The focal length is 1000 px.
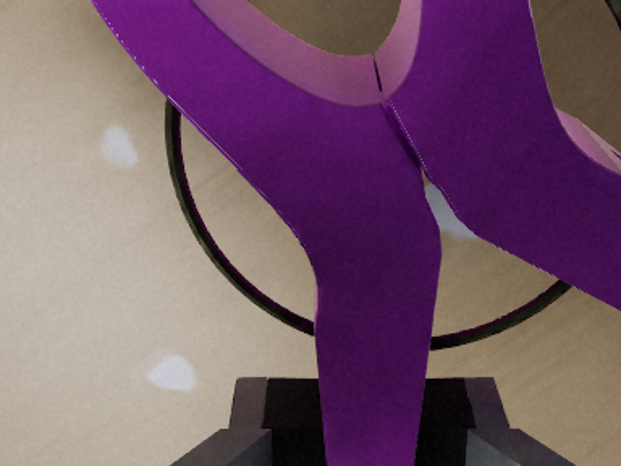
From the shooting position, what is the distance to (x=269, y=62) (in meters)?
0.12

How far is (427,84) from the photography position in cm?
12.0

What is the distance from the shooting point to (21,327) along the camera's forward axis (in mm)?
239

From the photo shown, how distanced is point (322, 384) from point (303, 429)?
0.040 ft

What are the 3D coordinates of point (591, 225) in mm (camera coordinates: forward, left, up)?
(127, -36, 1)

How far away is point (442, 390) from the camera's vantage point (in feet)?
0.51

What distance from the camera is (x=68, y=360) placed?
9.56 inches

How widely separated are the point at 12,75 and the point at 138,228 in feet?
0.14

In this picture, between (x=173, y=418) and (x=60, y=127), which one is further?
(x=173, y=418)

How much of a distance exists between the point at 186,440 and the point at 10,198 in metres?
0.08

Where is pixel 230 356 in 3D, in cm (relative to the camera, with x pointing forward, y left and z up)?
(24.3, 2.0, -3.0)

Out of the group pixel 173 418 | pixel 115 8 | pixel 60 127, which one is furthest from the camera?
pixel 173 418

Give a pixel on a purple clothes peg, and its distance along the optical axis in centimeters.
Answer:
[464,136], 12.3 centimeters

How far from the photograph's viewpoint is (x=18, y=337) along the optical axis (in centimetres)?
24.0

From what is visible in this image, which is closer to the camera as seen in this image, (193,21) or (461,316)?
(193,21)

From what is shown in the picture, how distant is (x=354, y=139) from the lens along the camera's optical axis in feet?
0.40

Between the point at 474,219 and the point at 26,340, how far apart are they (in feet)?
0.48

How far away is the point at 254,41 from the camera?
5.01 inches
